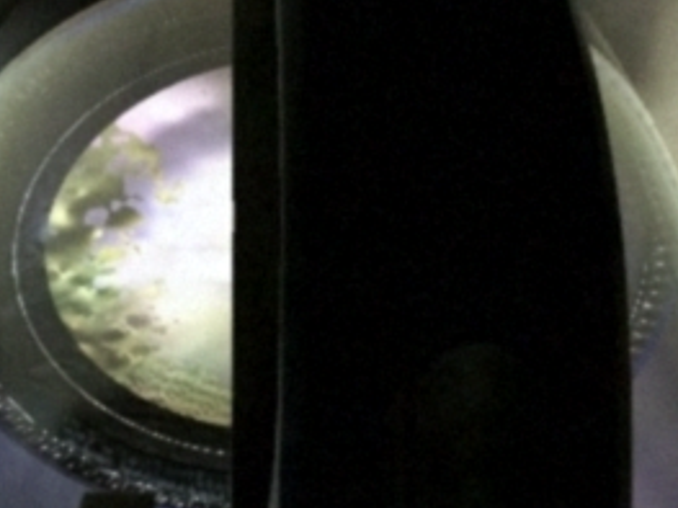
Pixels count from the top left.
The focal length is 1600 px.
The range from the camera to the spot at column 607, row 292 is 154 mm.
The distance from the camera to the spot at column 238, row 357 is 210 mm.
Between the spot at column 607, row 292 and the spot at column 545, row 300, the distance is 6 mm.
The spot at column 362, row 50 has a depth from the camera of 162 mm.
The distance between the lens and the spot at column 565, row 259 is 154 mm.
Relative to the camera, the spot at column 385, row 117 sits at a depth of 158 mm.
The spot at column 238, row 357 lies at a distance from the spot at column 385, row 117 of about 61 mm.
